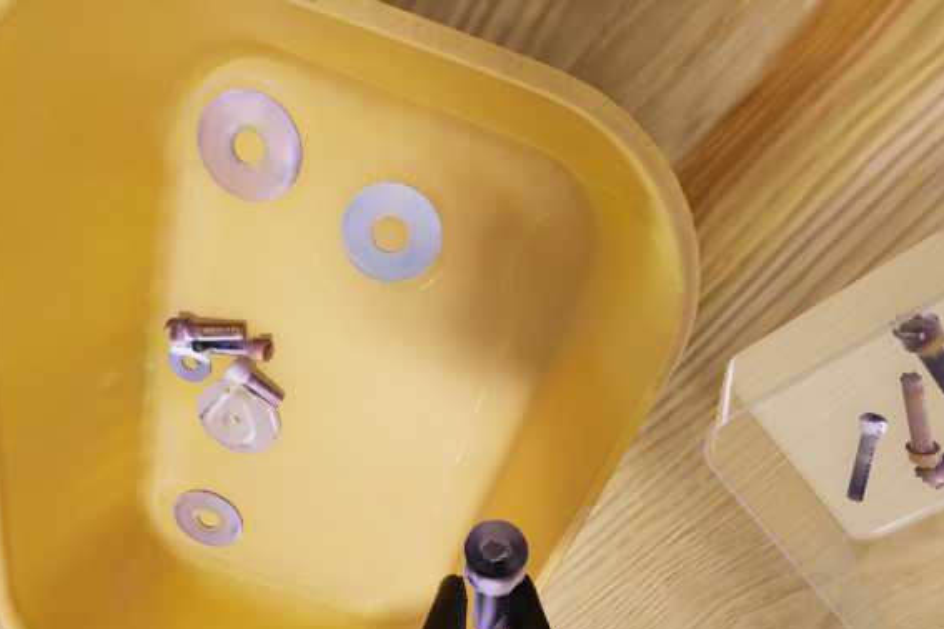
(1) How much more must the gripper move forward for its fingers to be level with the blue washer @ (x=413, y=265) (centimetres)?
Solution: Something like 9.3 cm.
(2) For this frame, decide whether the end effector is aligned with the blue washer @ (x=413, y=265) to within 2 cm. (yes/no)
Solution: No.
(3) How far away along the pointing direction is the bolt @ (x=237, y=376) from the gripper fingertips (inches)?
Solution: Estimated 3.5 in.
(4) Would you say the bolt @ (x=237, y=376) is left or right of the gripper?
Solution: That's left.
